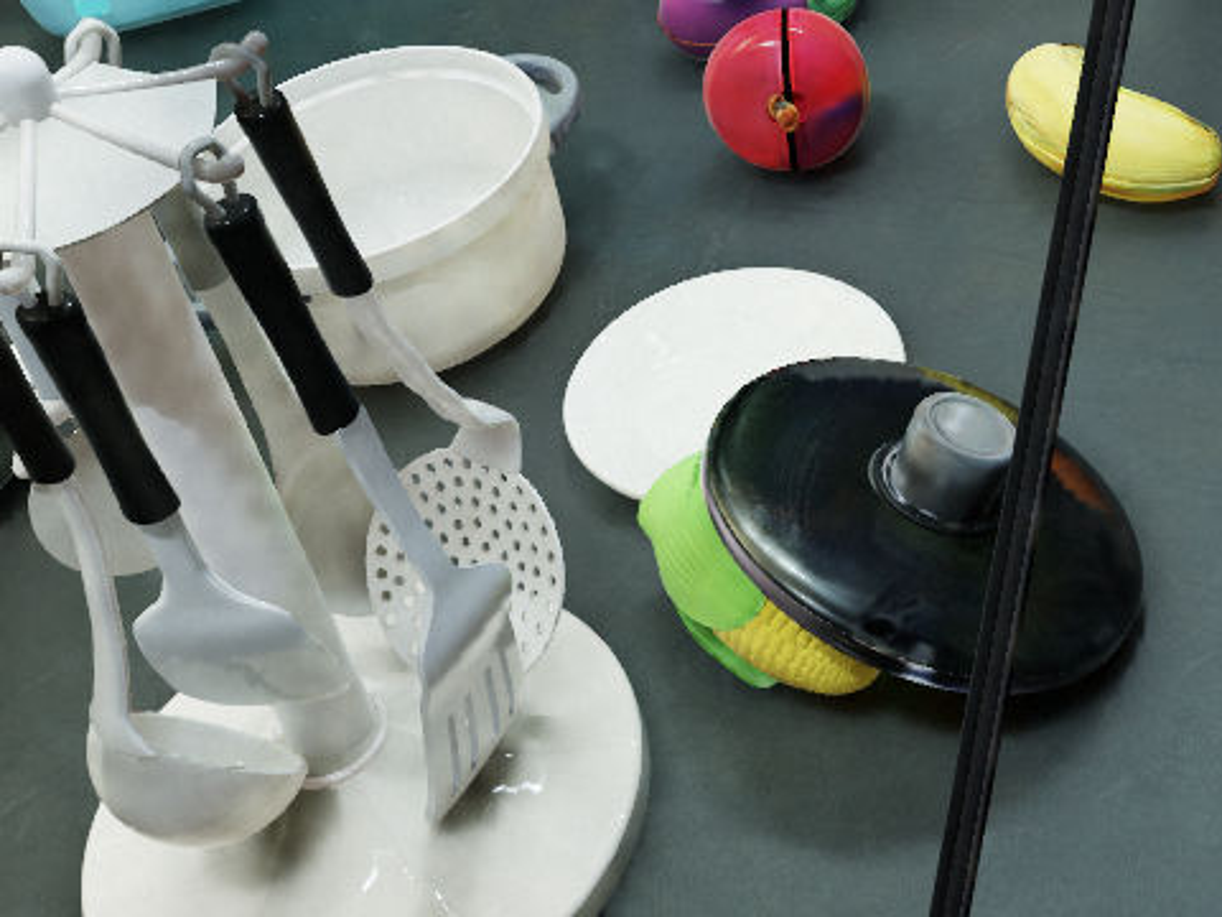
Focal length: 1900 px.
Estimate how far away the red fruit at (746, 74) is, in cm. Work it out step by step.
Real size ≈ 4.6 cm
Endpoints: (741, 20), (755, 165)
Apparent size = √((755 - 741)² + (165 - 20)²) = 146 px
Distance = focal length · real size / apparent size = 1900 · 4.6 / 146 = 59.9 cm
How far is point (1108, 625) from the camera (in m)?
0.447
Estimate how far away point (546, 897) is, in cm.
42.6
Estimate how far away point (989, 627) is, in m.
0.076
